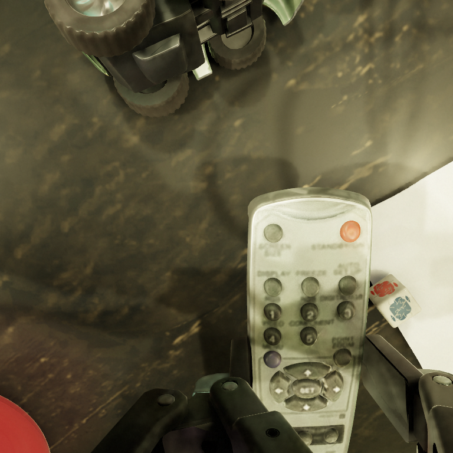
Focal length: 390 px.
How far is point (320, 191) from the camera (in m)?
0.141
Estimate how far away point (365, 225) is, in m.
0.141
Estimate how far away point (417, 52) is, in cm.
16.6
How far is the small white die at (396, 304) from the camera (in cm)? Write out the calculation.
True size ≈ 2.1 cm
Edges: (379, 281), (407, 319)
Apparent size = sqrt((407 - 379)^2 + (319 - 281)^2) = 47 px
Depth = focal length * true size / apparent size = 390 * 2.1 / 47 = 17.4 cm
